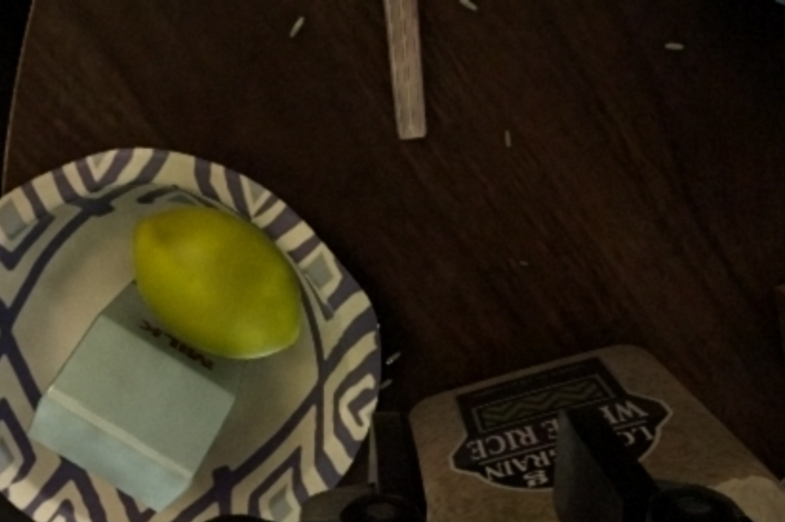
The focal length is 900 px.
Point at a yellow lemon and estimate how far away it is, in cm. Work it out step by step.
Location: (191, 284)
Endpoints: (137, 281), (296, 281)
Apparent size = 296 - 137 = 159 px
Physical size ≈ 5.1 cm
Depth = focal length · physical size / apparent size = 900 · 5.1 / 159 = 28.9 cm
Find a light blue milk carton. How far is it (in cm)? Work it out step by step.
Location: (124, 401)
Endpoints: (72, 351), (213, 445)
Apparent size = √((213 - 72)² + (445 - 351)²) = 169 px
Physical size ≈ 5.1 cm
Depth = focal length · physical size / apparent size = 900 · 5.1 / 169 = 27.2 cm
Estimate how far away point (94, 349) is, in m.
0.276
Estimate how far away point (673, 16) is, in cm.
30.6
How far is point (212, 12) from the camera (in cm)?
30.5
